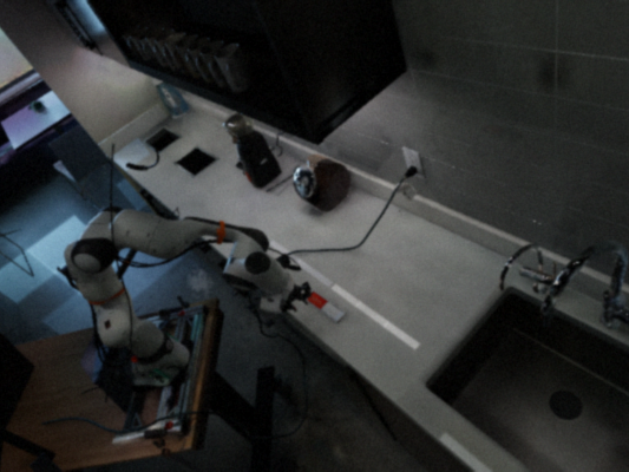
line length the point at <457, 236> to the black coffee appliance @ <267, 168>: 3.1 ft.
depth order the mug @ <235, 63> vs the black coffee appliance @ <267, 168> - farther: The black coffee appliance.
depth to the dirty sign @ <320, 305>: 5.2 ft.
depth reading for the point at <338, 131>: 5.8 ft.
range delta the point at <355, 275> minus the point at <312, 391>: -2.4 ft.
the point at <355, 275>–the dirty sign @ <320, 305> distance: 0.5 ft.
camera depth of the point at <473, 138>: 4.0 ft.
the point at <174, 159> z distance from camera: 8.8 ft.
